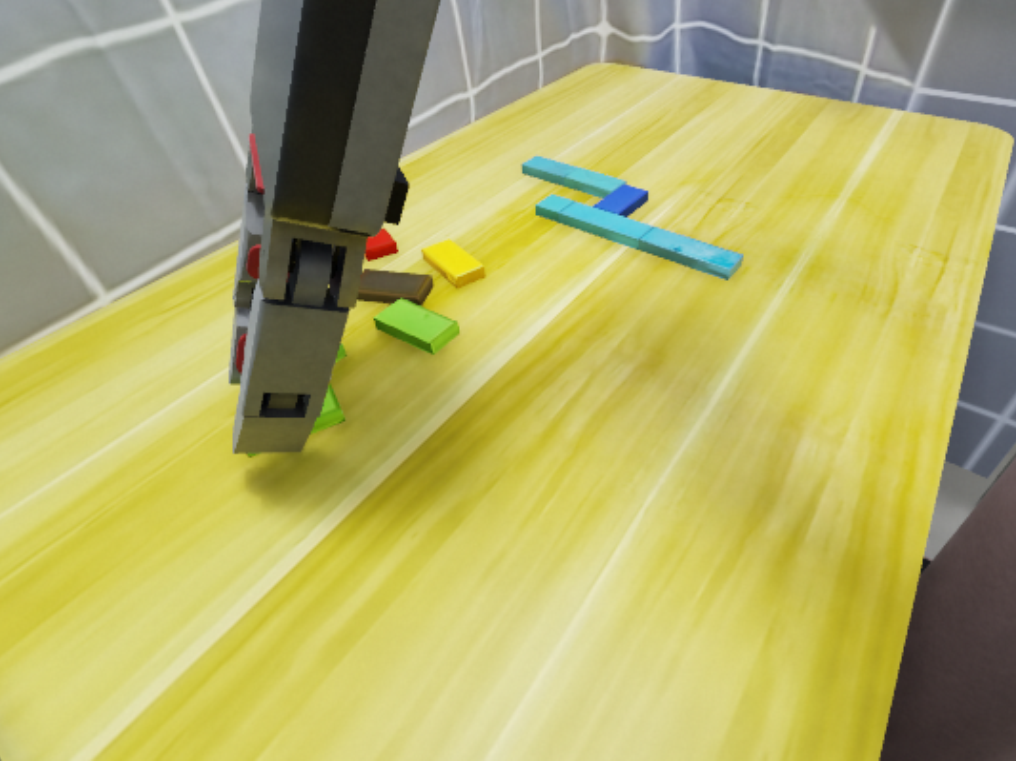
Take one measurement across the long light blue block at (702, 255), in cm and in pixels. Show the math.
True size ≈ 9.0 cm
Edge pixels: (642, 236), (739, 268)
Size in pixels = √((739 − 642)² + (268 − 236)²) = 102 px
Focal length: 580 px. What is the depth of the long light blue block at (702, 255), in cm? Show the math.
Distance = focal length × true size / size in pixels = 580 × 9.0 / 102 = 51.2 cm
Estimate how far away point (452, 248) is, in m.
0.505
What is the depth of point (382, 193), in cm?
22.9
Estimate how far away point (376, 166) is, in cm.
22.2
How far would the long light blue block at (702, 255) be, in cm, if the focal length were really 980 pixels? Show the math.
Distance = focal length × true size / size in pixels = 980 × 9.0 / 102 = 86.5 cm
